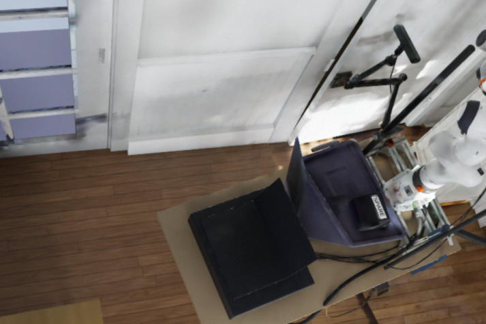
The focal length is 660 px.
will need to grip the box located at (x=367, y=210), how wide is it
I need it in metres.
Roughly 0.14 m

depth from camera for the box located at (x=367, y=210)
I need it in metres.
Roughly 2.61 m

